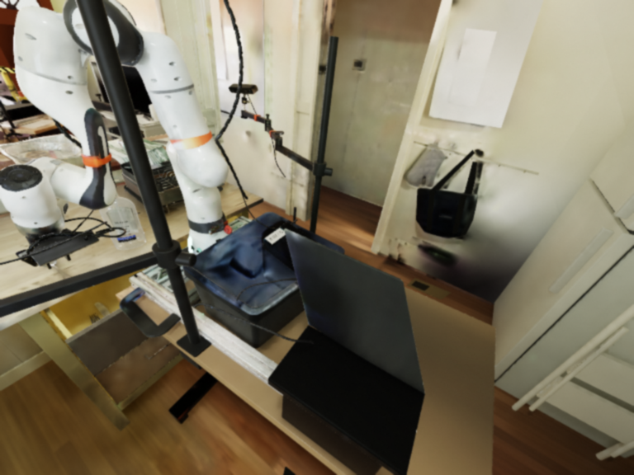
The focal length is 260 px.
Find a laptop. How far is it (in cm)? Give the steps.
Pixel: (372, 355)
Opposite edges: (290, 348), (418, 361)
Apparent size = sqrt((418 - 290)**2 + (361 - 348)**2) = 129 px
Actual size ~ 25.6 cm
Depth = focal length * actual size / apparent size = 260 * 25.6 / 129 = 51.6 cm
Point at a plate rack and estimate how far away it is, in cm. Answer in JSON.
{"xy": [177, 195], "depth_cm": 119.3}
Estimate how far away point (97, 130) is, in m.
0.619
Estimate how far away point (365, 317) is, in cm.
49.9
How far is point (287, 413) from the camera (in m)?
0.563
